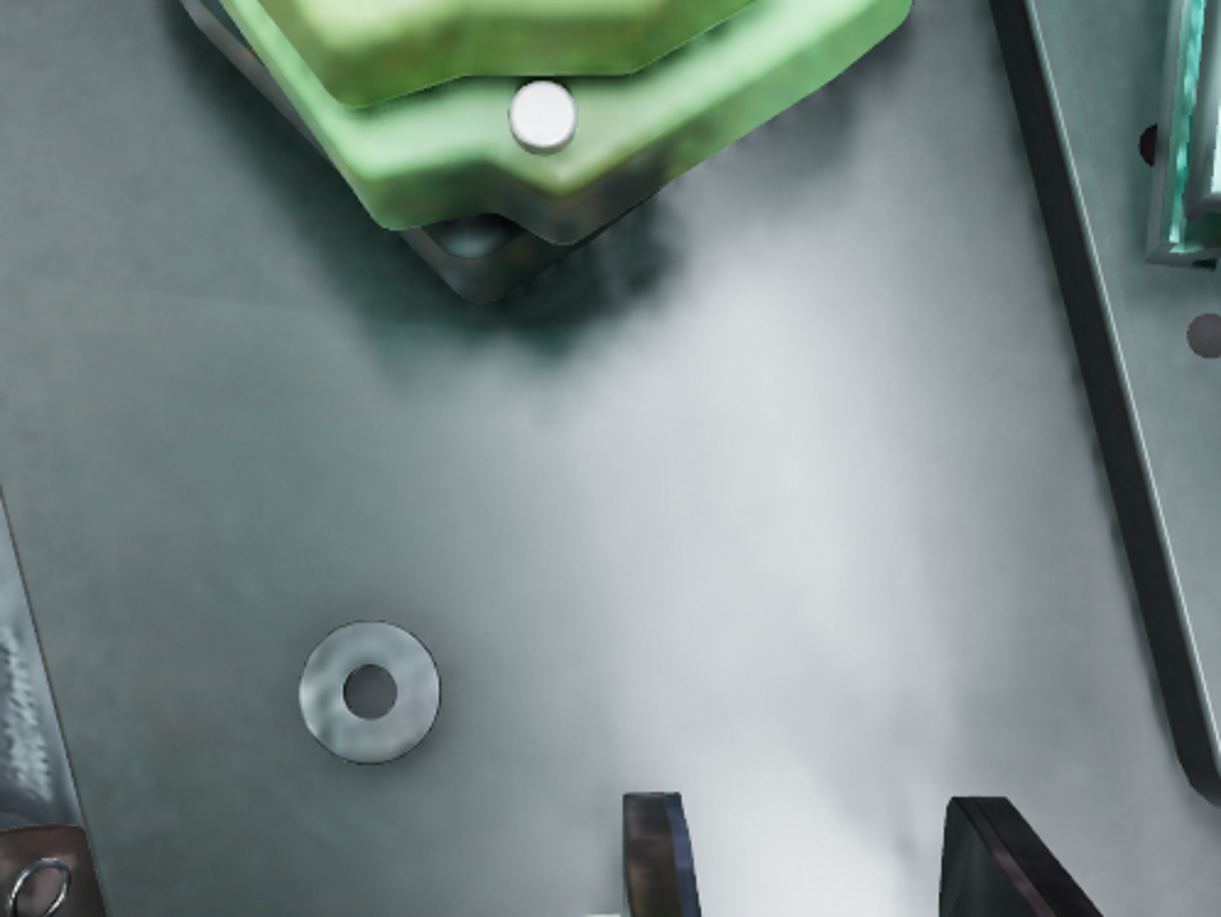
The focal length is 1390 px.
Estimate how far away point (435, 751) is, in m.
0.19
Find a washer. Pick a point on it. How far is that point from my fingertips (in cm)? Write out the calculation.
Where the fingertips would meet: at (808, 864), depth ≈ 16.6 cm
Washer: at (413, 717), depth ≈ 18.4 cm
Forward = object depth − fingertip depth = 18.4 − 16.6 = 1.8 cm
Right of the fingertips ≈ -5.0 cm
Down from the fingertips ≈ -1.5 cm
Straight-line distance = √(forward² + right² + down²) = √(1.8² + (-5.0)² + (-1.5)²) = 5.5 cm
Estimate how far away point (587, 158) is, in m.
0.14
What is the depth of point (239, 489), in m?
0.19
